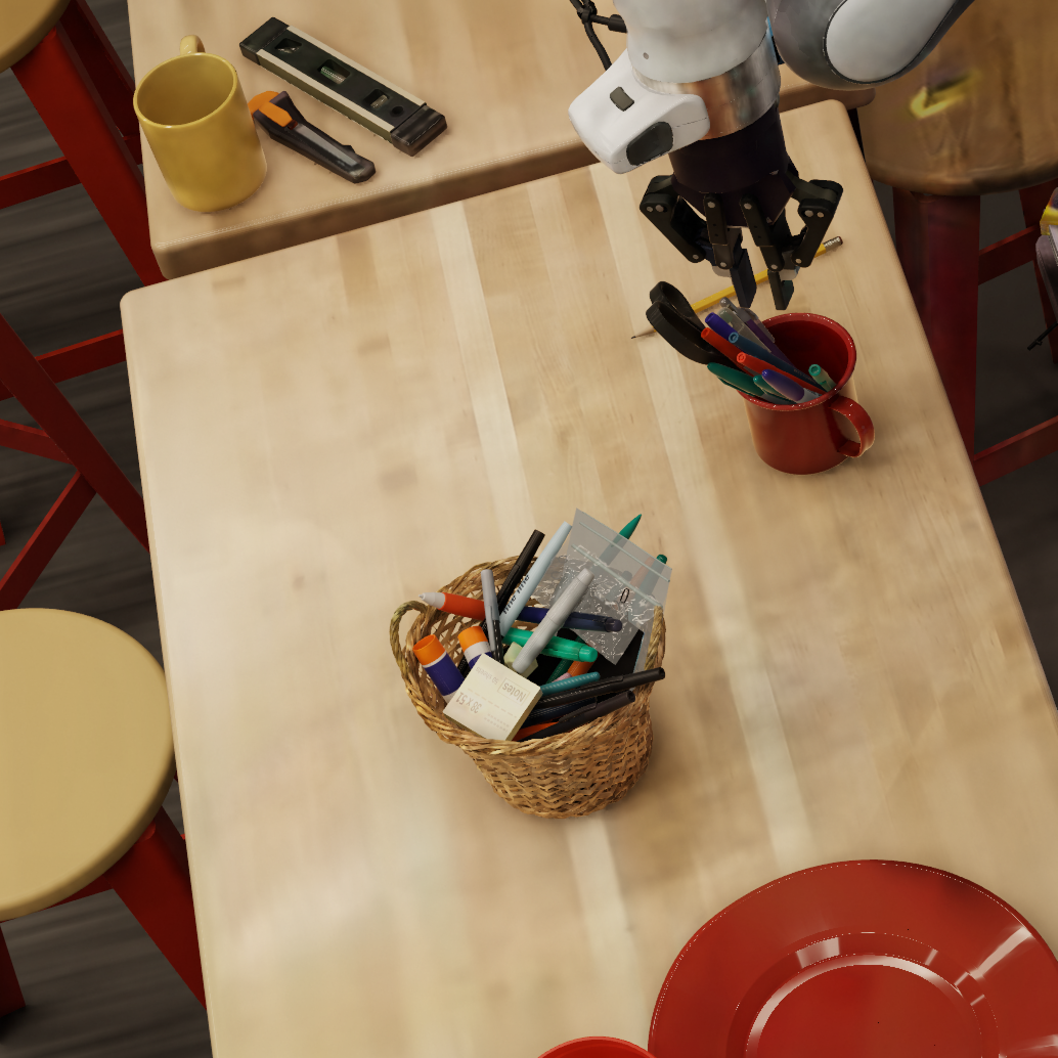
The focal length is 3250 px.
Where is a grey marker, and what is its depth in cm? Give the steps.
Pixel: (539, 643)
Edges: (515, 670), (591, 571)
Span in pixels = √((591 - 515)² + (670 - 571)²) = 125 px
Real span ≈ 8.3 cm
Depth = focal length × real span / span in pixels = 3250 × 8.3 / 125 = 215.8 cm
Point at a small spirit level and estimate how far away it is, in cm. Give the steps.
Pixel: (346, 92)
Edges: (330, 107), (357, 63)
Span in pixels = √((357 - 330)² + (107 - 63)²) = 52 px
Real span ≈ 4.3 cm
Depth = focal length × real span / span in pixels = 3250 × 4.3 / 52 = 268.8 cm
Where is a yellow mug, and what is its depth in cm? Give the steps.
Pixel: (195, 117)
Edges: (171, 58), (234, 206)
Span in pixels = √((234 - 171)² + (206 - 58)²) = 161 px
Real span ≈ 12.8 cm
Depth = focal length × real span / span in pixels = 3250 × 12.8 / 161 = 258.4 cm
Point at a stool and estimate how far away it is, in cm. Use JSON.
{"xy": [71, 712], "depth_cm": 277.7}
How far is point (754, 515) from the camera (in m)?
2.32
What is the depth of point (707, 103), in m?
1.99
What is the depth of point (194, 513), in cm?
244.7
